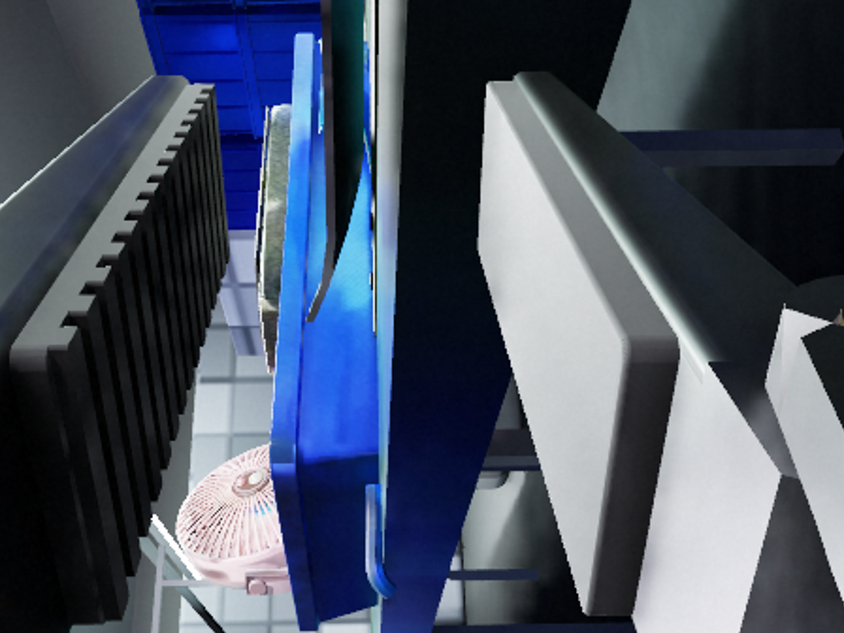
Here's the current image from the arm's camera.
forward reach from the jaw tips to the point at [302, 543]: 25.6 centimetres.
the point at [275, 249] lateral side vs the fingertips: Left.
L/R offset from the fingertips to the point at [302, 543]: Left by 2.9 centimetres.
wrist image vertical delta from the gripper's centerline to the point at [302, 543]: Down by 26.9 centimetres.
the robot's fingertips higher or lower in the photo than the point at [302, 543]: Higher.
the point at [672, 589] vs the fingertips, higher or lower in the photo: Lower.
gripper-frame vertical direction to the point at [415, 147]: Down.
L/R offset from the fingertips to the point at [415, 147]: Right by 1.0 centimetres.
